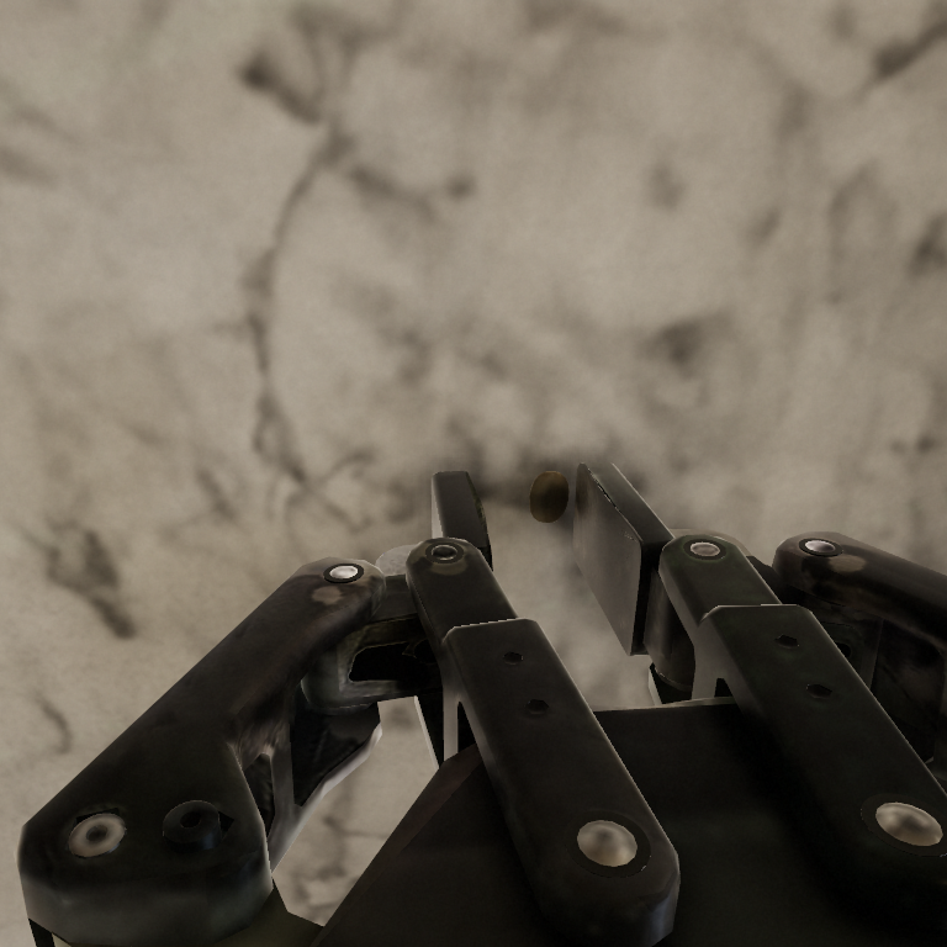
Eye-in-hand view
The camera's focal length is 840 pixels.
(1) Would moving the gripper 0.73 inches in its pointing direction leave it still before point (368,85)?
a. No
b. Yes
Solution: a. No
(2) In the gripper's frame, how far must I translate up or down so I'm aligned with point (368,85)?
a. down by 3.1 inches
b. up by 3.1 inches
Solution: b. up by 3.1 inches
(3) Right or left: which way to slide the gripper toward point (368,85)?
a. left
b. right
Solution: a. left
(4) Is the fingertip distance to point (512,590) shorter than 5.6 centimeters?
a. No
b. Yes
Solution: b. Yes
